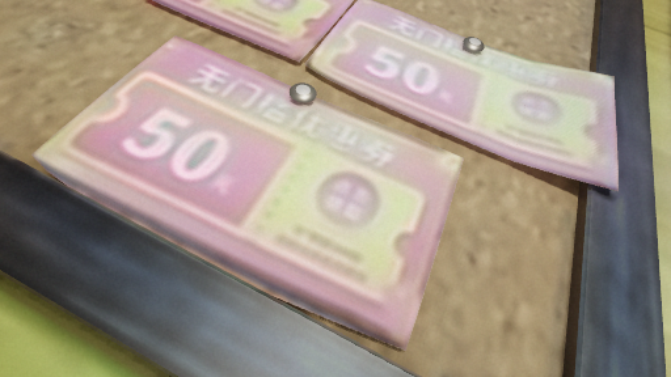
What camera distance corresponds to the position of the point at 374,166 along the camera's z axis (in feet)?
0.403

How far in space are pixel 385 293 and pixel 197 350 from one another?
0.167 ft

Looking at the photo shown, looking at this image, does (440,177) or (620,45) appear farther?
(620,45)

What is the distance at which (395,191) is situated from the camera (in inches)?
4.65

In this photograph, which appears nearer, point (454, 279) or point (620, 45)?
point (454, 279)

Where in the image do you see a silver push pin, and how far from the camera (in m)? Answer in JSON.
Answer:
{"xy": [298, 89], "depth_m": 0.134}

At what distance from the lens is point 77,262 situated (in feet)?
0.293

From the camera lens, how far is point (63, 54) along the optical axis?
13.3 centimetres

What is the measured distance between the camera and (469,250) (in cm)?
11.3

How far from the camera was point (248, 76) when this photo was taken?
0.452 feet

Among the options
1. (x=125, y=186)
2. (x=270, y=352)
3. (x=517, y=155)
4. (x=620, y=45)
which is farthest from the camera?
(x=620, y=45)

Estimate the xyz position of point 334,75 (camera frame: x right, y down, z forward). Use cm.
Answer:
(0.0, -4.7, 14.4)

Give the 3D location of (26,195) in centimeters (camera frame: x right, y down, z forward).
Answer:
(-8.6, 0.2, 9.7)

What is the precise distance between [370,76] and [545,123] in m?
0.076

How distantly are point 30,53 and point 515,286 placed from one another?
191mm

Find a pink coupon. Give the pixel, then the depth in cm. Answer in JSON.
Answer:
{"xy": [458, 75], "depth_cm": 15.6}

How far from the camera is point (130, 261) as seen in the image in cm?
9.1

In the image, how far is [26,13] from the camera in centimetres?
14.1

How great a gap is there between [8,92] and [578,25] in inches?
10.64
